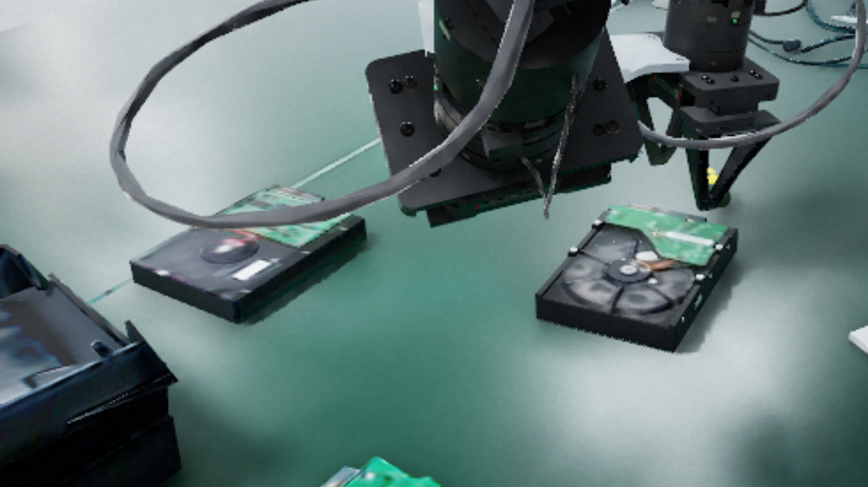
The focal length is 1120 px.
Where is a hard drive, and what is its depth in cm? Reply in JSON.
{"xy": [624, 264], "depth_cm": 79.1}
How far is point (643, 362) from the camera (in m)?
0.732
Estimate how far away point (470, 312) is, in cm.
78.7
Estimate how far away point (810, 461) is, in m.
0.645
